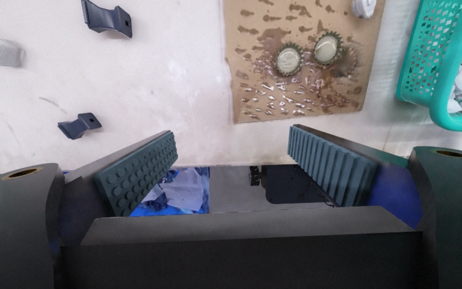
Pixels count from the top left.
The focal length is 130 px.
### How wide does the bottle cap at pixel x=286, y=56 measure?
2.9 cm

